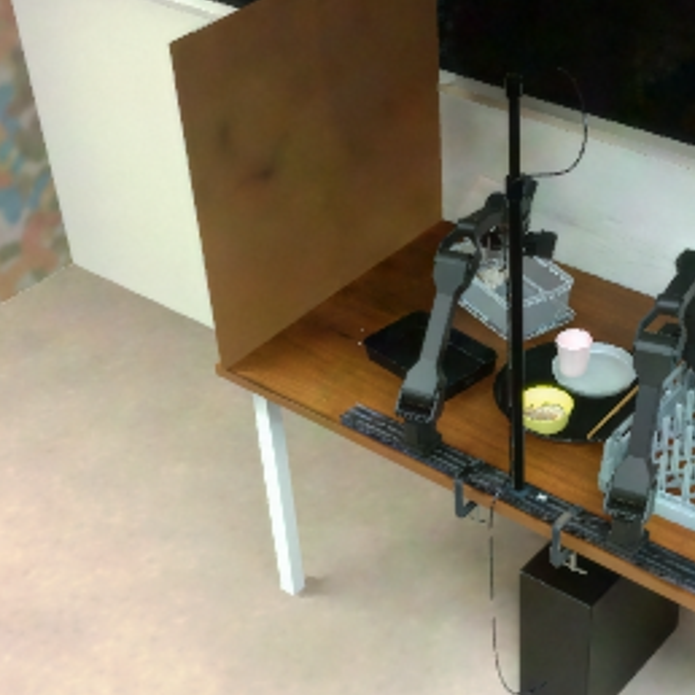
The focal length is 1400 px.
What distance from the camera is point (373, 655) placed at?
3.404 metres

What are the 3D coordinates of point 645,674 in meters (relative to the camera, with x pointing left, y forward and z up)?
(-0.715, 3.279, -0.786)

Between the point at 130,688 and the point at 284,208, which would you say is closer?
the point at 284,208

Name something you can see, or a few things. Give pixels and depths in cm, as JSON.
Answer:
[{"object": "grey plate", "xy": [604, 365], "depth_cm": 305.9}]

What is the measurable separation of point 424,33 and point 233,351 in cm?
87.3

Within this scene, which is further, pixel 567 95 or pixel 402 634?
pixel 402 634

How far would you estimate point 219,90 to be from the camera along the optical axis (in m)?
2.857

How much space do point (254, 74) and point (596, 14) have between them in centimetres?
76.7

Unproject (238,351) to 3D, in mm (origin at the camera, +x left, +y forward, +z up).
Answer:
(244, 3179, -11)

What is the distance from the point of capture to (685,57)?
2.970 m

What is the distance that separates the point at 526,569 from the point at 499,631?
474 millimetres

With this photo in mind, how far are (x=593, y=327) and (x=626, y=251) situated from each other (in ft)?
0.699

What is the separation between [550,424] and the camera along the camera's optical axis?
9.348 feet

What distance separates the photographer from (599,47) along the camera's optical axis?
3109 mm

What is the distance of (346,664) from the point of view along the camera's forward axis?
11.120ft

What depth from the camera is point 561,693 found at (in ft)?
10.265

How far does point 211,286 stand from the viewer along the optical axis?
303.5cm
